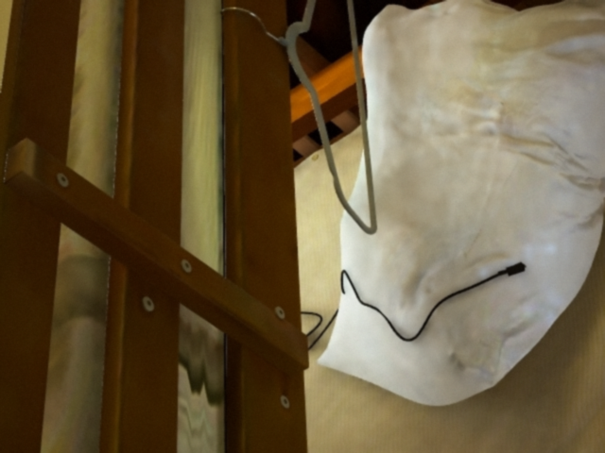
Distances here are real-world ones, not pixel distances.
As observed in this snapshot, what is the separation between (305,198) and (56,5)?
3.979 feet

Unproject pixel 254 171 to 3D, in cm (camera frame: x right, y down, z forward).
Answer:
(-5.1, -5.9, 168.6)

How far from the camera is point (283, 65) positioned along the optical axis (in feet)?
6.109

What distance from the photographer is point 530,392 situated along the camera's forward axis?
221.6 centimetres

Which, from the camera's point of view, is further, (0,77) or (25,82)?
(0,77)

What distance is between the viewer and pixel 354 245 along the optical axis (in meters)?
2.316

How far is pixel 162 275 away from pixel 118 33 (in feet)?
1.091

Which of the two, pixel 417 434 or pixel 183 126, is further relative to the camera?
pixel 417 434

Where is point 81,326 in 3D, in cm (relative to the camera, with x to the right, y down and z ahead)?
(-19.2, 8.7, 137.0)

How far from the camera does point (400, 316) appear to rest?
2.191m

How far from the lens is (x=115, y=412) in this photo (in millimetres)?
1309

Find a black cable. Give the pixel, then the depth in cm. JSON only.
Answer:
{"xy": [519, 266], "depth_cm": 212.2}

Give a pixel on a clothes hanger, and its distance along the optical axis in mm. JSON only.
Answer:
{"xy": [290, 43], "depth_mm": 1885}

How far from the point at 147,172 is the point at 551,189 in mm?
817

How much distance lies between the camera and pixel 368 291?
2.272 meters

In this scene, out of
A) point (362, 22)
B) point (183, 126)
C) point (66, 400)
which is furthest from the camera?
point (362, 22)

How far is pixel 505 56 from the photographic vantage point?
229.3 centimetres

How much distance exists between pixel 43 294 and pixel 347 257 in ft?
3.548

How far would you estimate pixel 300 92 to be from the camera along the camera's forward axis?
2715 mm
